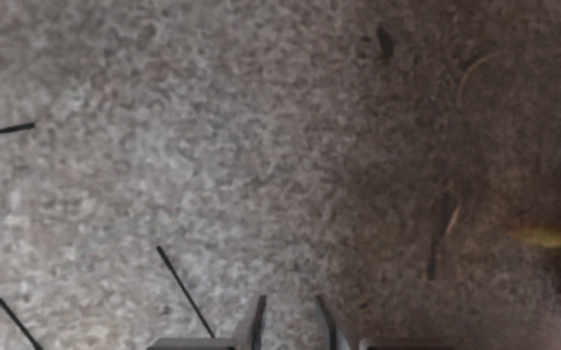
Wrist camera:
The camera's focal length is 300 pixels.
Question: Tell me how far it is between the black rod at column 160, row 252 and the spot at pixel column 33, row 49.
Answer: Roughly 0.176 metres.

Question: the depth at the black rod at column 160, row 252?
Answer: Roughly 0.238 metres.

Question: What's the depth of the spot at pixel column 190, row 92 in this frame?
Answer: Roughly 0.241 metres.

